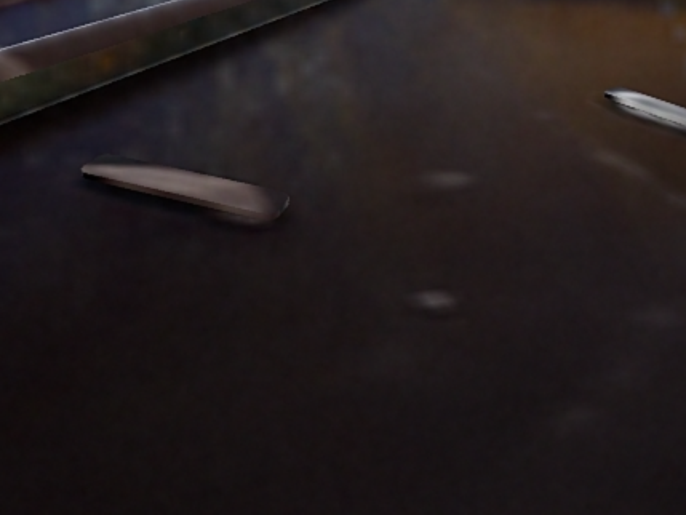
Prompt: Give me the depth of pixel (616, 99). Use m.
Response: around 0.234 m

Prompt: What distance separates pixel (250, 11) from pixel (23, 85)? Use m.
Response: around 0.106 m

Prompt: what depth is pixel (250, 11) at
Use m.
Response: around 0.260 m

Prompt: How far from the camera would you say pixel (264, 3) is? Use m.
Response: around 0.267 m

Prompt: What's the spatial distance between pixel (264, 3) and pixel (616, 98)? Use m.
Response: around 0.126 m

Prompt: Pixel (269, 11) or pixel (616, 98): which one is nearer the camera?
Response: pixel (616, 98)

